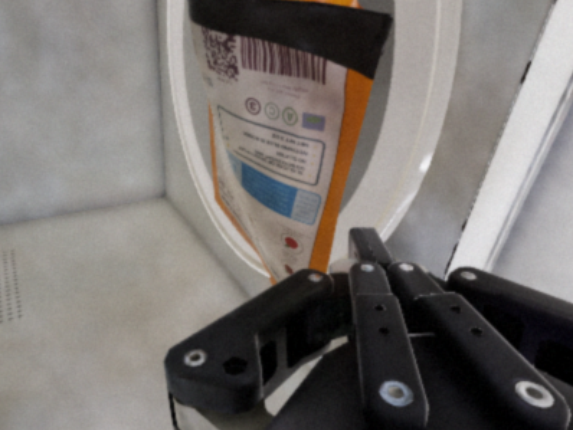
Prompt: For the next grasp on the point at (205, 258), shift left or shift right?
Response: left

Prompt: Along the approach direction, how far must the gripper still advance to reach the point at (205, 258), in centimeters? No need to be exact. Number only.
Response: 15

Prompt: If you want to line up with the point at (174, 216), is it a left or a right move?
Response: left

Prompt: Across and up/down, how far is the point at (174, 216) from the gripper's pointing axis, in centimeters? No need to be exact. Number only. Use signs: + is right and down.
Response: -15, 7

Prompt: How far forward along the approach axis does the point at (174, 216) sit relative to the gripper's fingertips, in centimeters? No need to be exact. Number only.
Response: 22

